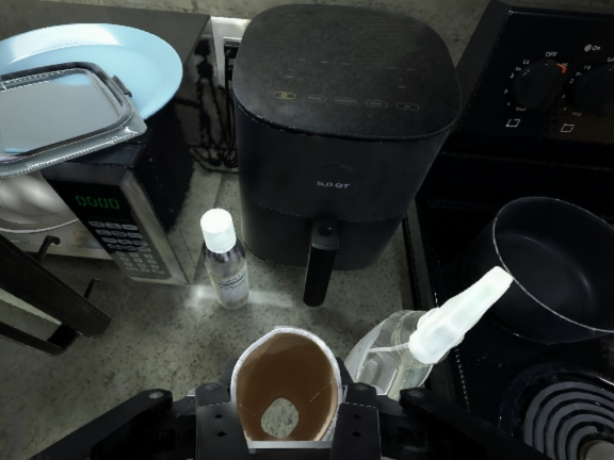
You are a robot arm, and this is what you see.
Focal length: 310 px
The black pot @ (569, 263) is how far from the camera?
20.5 in
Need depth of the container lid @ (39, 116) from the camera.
10.6 in
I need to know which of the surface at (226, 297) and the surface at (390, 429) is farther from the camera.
the surface at (226, 297)
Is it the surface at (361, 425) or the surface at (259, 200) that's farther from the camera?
the surface at (259, 200)
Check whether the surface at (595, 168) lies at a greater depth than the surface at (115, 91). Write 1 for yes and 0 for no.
1
